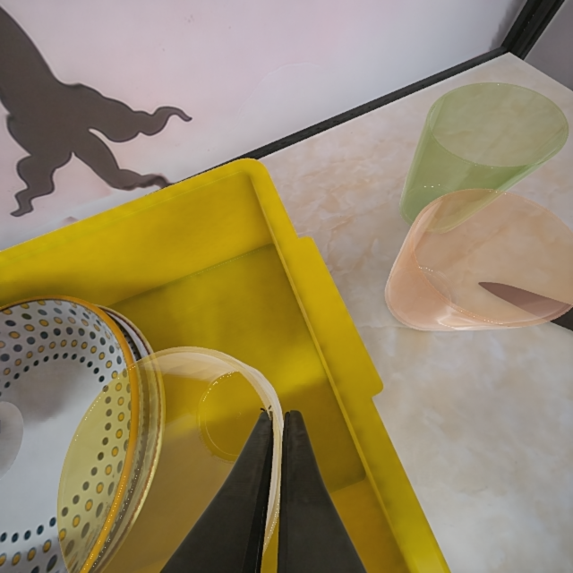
Q: If I'm looking through this camera, how far away is the translucent orange cup at (524, 249) in centimeters? Tell me briefly.
A: 14.0 centimeters.
Q: Give me the direct distance from the spot at (261, 329) to the translucent green cup at (490, 146). [centimeters] Tell me briefly.
A: Best guess: 25.6 centimeters.
Q: Determine whether the spot at (37, 485) is located at a distance greater than 9 centimeters from the camera.
A: yes
Q: Estimate depth: the translucent green cup at (490, 146). [centimeters] Tell me briefly.
A: Looks like 18.8 centimeters.
Q: Range to the spot at (261, 329) in centimeters? Tell me briefly.
A: 20.6 centimeters from the camera.
Q: How far into the scene is the spot at (113, 210), counting from the camera in centimeters? Tell me briefly.
A: The spot at (113, 210) sits about 15.1 centimeters away.
Q: Estimate the camera's range to the spot at (58, 440). [centimeters] Tell me briefly.
A: About 16.3 centimeters from the camera.
Q: In this picture, how far from the camera is the spot at (276, 144) in centimeters? Tell me briefly.
A: About 31.6 centimeters.
